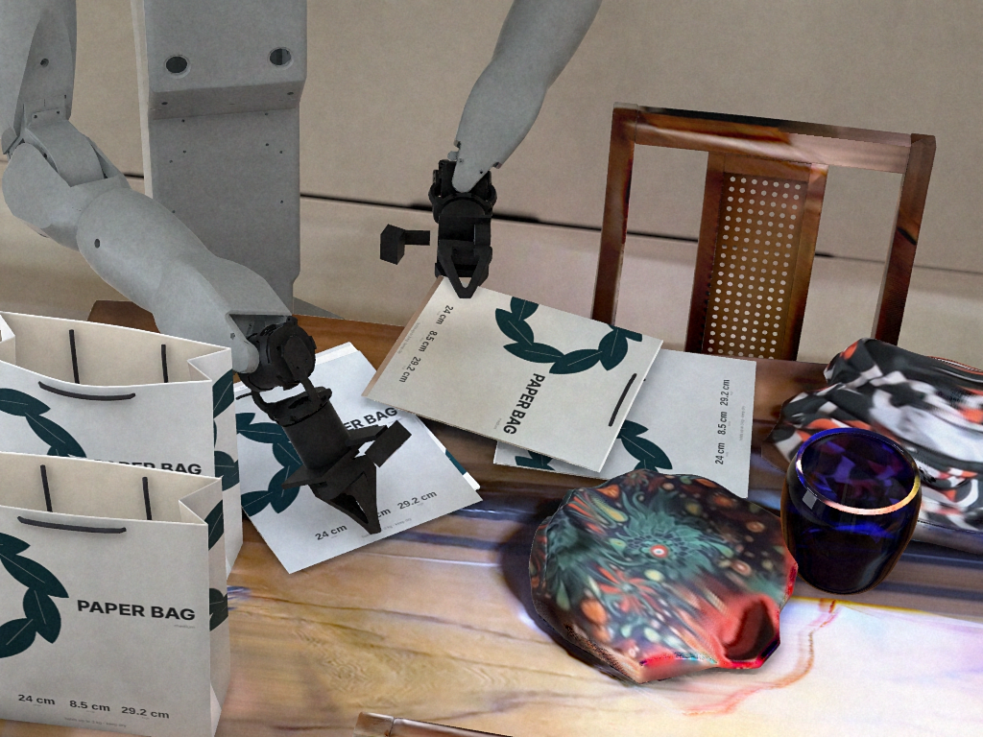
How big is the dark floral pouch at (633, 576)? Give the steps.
Real span ≈ 28.7 cm
Edges: (530, 591), (791, 555)
Apparent span = sqrt((791 - 530)^2 + (591 - 555)^2) = 263 px
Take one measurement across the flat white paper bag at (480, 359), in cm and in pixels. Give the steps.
Real span ≈ 29.3 cm
Edges: (400, 334), (631, 406)
Apparent span = sqrt((631 - 400)^2 + (406 - 334)^2) = 242 px
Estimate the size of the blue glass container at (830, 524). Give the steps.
Real span ≈ 18.1 cm
Edges: (827, 592), (868, 430)
Apparent span = sqrt((868 - 827)^2 + (592 - 430)^2) = 167 px
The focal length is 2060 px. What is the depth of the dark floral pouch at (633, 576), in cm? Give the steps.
Depth = focal length * real span / apparent span = 2060 * 28.7 / 263 = 224.8 cm
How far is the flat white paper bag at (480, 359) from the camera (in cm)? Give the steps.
Depth = focal length * real span / apparent span = 2060 * 29.3 / 242 = 249.4 cm
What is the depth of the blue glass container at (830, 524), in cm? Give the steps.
Depth = focal length * real span / apparent span = 2060 * 18.1 / 167 = 223.3 cm
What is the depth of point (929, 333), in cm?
359.7
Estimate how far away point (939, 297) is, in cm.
354.5
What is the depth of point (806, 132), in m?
2.414
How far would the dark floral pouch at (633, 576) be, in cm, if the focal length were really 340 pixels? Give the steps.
Depth = focal length * real span / apparent span = 340 * 28.7 / 263 = 37.1 cm
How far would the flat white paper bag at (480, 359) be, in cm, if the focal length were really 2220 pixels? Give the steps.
Depth = focal length * real span / apparent span = 2220 * 29.3 / 242 = 268.8 cm
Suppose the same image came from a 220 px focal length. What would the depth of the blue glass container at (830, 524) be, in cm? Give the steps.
Depth = focal length * real span / apparent span = 220 * 18.1 / 167 = 23.8 cm
